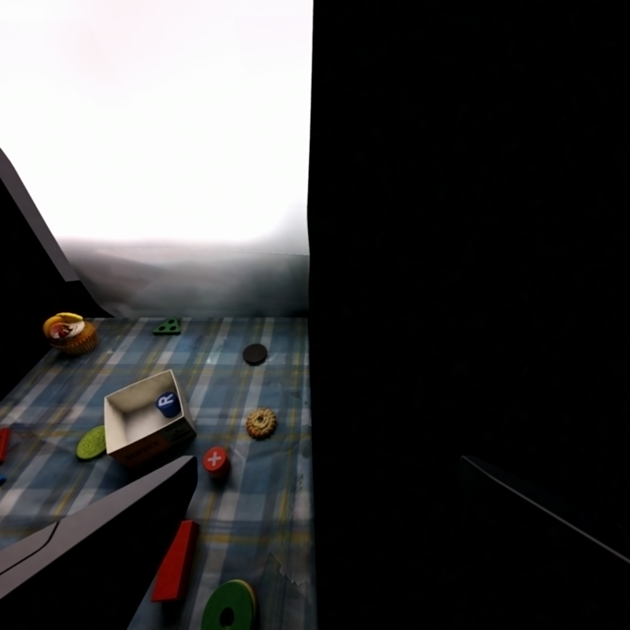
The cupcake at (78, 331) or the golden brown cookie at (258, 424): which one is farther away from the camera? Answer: cupcake
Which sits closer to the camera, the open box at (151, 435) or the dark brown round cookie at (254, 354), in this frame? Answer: open box
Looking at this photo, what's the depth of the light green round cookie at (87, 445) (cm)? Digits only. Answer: 35.4
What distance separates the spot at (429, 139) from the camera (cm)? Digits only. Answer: 44.7
